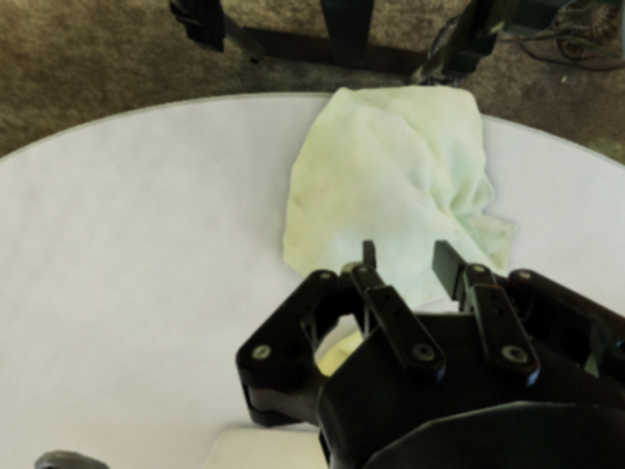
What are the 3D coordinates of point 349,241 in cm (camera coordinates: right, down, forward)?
(3.1, 0.5, 19.3)

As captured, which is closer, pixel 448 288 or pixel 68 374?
pixel 448 288

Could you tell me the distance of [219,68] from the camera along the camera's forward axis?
86.3 cm

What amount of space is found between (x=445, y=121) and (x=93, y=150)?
0.28 m

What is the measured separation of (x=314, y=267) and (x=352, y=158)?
0.10 metres

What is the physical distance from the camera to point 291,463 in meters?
0.31

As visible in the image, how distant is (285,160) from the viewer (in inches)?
8.49

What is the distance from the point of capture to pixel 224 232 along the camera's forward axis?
0.25 metres

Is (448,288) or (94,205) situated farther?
(94,205)

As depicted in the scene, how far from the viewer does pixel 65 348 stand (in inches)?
13.65

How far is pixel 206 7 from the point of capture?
0.22 metres

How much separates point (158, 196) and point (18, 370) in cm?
32.3

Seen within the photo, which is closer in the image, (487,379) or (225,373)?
(487,379)

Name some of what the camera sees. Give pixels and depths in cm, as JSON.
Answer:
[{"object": "cord", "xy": [624, 14], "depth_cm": 12.1}]

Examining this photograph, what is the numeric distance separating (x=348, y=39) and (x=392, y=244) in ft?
1.73

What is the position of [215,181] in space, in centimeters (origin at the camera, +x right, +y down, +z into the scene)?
(-7.7, -4.5, 23.3)

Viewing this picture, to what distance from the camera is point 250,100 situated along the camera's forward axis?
0.20 m

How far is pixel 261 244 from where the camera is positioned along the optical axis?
25.0cm
